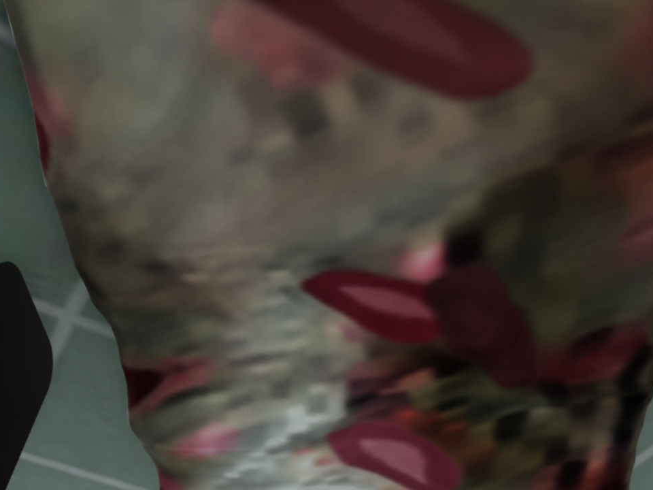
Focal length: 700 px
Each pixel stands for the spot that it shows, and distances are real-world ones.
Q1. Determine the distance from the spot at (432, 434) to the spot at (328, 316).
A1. about 2.7 centimetres

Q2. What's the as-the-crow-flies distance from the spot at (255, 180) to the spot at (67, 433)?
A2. about 10.4 centimetres

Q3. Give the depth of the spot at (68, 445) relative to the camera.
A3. about 15.3 centimetres

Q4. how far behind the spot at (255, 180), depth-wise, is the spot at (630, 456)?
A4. about 2.8 centimetres

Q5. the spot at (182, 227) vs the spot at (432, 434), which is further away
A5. the spot at (432, 434)

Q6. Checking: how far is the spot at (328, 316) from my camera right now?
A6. about 8.3 centimetres

